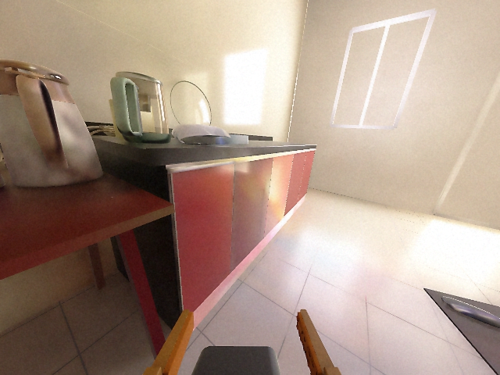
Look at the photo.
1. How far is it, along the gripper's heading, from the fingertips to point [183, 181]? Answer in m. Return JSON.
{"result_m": 0.349}
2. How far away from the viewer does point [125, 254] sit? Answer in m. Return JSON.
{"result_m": 0.401}
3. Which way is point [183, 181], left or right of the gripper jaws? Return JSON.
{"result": "left"}
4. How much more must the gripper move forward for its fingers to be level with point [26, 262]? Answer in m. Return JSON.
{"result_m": 0.063}
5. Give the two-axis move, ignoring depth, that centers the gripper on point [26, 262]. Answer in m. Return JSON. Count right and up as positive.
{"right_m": -0.242, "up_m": 0.004}
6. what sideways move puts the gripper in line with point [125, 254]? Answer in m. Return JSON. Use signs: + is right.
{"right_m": -0.314}
